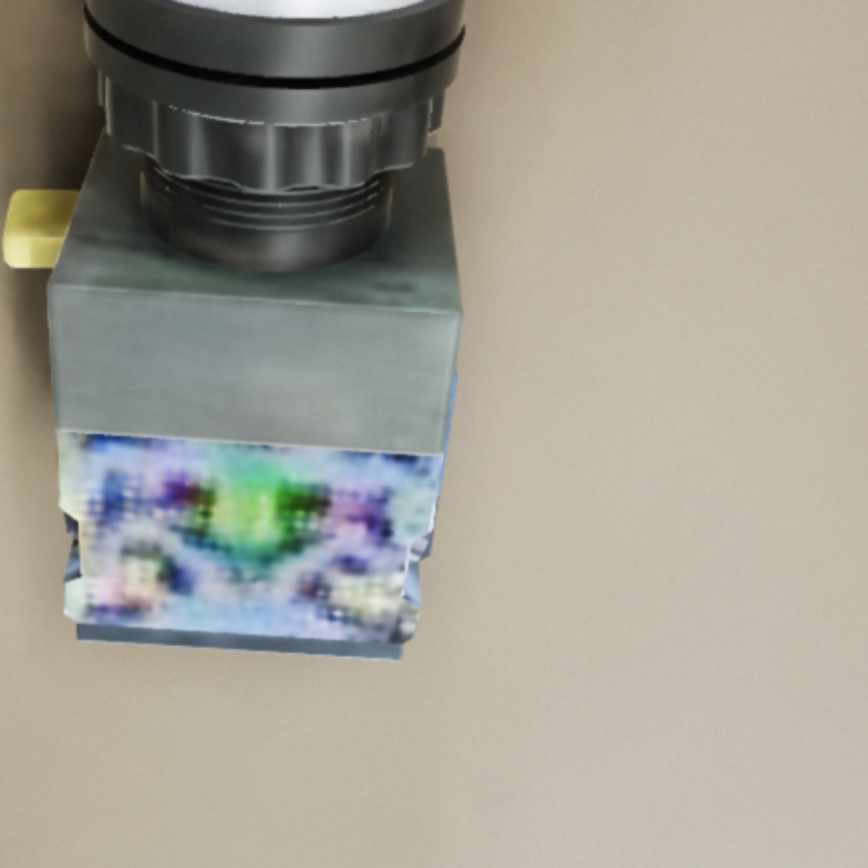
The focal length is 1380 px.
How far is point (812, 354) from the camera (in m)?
0.142
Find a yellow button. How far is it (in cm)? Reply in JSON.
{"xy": [243, 526], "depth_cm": 11.9}
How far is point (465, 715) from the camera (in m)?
0.170
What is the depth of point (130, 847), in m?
0.184
